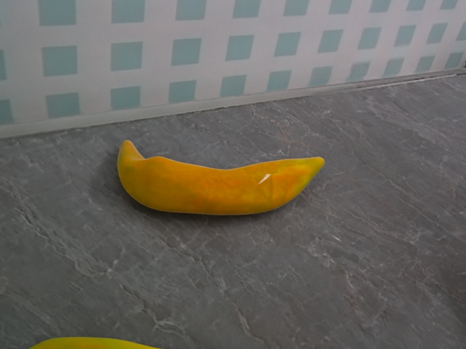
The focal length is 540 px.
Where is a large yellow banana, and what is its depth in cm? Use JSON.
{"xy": [142, 174], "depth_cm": 39.8}
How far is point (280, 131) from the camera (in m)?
0.535
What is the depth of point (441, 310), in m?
0.385
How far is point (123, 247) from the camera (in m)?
0.377
